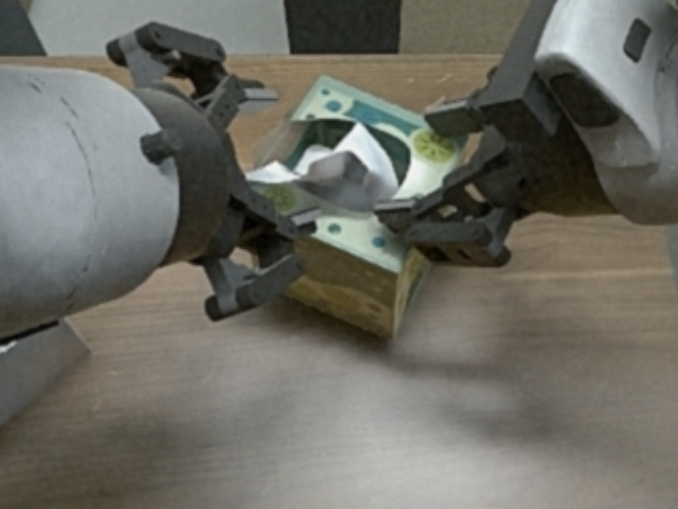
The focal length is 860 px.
Between the white tissue at pixel [365, 149] and the surface at [135, 341], the distance is 24.0 cm.
From the viewpoint of this photo, the surface at [37, 220] is 26.4 cm away.
A string stretched from the surface at [176, 159] to the surface at [246, 212] would measure 8.1 cm.
In this image, the depth of the surface at [135, 341] is roughly 64.3 cm.
